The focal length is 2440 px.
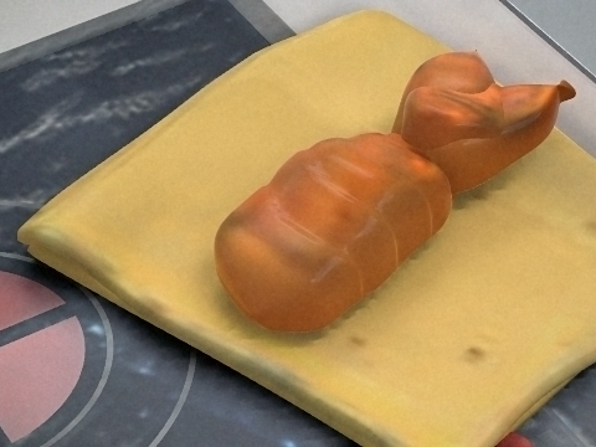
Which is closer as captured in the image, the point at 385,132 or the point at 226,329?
the point at 226,329

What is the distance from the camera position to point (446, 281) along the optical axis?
0.438 meters

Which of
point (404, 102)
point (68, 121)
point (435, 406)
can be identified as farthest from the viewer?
point (68, 121)

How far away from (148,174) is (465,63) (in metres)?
0.063

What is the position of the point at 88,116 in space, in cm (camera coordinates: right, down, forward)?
(-4.2, -2.2, 49.0)

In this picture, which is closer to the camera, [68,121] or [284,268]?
[284,268]

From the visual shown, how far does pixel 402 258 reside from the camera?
437 millimetres

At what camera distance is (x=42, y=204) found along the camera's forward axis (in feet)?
1.541

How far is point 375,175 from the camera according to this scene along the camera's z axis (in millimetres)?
434

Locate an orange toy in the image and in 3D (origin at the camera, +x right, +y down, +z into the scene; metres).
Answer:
[474, 127], at (0.032, -0.017, 0.444)

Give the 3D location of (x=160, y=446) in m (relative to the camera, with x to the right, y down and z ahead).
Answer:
(-0.023, 0.038, 0.418)

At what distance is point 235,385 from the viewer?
42.8 centimetres

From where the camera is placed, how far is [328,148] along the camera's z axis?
0.440 metres

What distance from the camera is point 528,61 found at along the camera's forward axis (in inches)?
19.73

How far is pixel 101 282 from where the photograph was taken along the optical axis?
444 mm

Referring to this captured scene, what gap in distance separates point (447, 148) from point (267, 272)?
4.4 cm

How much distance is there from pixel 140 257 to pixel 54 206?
0.82 inches

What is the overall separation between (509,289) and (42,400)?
8.5 centimetres
